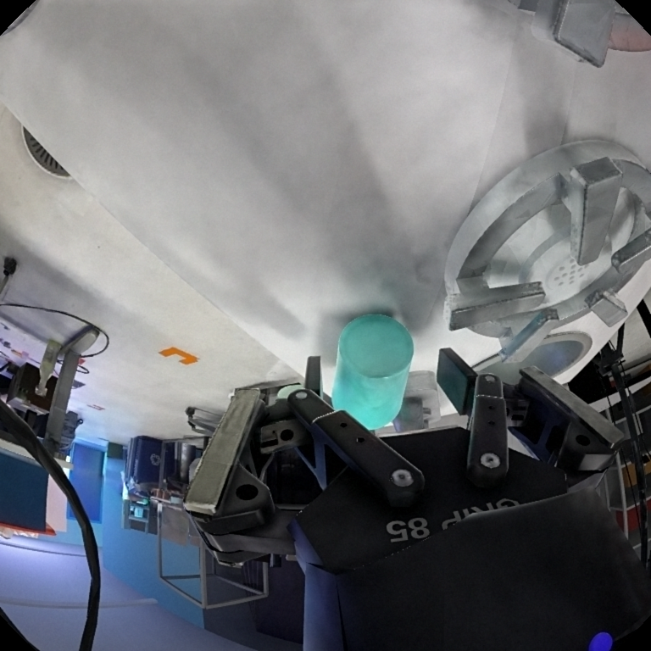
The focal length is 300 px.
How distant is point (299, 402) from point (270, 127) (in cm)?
9.5

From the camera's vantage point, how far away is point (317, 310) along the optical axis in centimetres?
15.3

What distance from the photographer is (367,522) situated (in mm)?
61

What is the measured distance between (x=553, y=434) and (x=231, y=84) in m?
0.163

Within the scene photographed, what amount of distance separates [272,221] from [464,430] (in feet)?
0.329

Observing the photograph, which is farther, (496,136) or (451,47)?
(496,136)

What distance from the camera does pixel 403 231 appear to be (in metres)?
0.109

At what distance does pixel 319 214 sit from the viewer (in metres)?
0.102

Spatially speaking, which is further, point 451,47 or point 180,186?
point 180,186

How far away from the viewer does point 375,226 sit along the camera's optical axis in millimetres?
107

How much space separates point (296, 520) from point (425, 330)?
139mm

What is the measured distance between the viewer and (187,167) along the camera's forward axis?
0.080 metres

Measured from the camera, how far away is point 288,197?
9.4cm

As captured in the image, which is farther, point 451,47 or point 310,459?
point 310,459

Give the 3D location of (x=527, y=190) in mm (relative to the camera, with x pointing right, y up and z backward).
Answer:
(67, 45, -77)

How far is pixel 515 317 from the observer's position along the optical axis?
15.8cm

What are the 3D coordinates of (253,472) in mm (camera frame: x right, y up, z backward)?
(-25, -51, -94)
